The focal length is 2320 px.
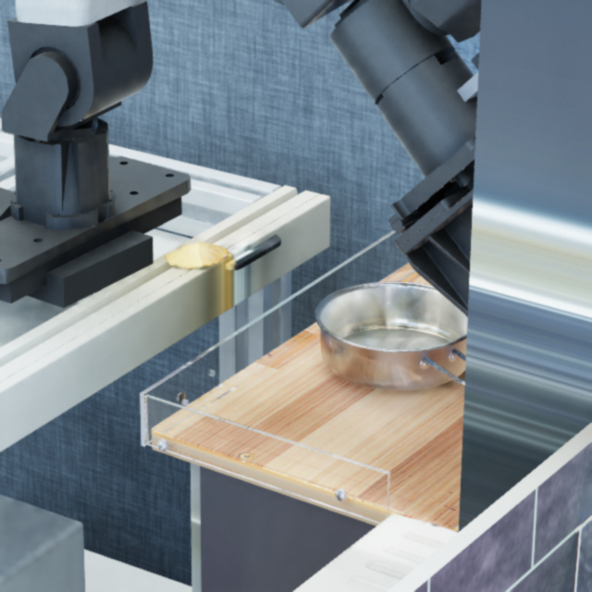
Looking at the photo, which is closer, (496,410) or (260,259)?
(496,410)

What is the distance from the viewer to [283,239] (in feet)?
5.317

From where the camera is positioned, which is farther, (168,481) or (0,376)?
(168,481)

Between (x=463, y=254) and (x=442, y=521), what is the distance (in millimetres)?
179

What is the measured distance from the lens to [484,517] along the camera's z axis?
3.413 ft

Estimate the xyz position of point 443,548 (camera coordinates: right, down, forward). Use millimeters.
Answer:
(64, 111, 1015)

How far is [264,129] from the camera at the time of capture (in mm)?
1806

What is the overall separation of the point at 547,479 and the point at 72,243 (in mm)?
500

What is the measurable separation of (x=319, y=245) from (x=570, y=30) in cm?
60.1

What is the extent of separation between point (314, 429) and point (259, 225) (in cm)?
31.4

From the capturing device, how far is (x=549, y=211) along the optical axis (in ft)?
3.686

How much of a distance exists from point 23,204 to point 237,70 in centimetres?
33.6

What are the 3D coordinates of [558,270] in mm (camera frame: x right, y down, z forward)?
(128, -12, 1132)

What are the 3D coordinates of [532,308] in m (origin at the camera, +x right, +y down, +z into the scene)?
(0.117, 0.006, 1.149)

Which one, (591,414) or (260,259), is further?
(260,259)

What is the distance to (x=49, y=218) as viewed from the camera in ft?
4.923

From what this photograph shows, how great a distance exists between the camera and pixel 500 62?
111.0 centimetres

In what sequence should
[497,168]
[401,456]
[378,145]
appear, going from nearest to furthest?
[497,168]
[401,456]
[378,145]

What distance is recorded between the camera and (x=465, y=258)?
1.340 m

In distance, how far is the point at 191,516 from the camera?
134.8 cm

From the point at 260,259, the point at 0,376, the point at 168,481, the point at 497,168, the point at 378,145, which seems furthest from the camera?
the point at 168,481

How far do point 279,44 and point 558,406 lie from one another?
67.2 centimetres

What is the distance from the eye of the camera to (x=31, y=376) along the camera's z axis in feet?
4.597
